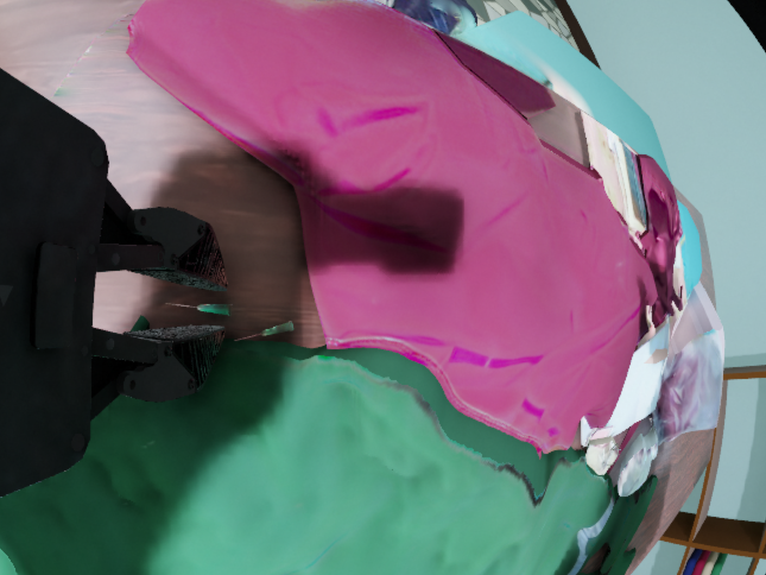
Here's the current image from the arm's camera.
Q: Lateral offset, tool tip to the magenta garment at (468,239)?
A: Right 15 cm
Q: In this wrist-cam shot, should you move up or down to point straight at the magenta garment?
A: Up
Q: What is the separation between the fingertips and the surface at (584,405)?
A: About 32 cm
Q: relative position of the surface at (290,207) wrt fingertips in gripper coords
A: Right 3 cm, then up 7 cm, then forward 3 cm
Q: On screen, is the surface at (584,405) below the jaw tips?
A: Yes
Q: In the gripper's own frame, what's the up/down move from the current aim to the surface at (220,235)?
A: Up 4 cm
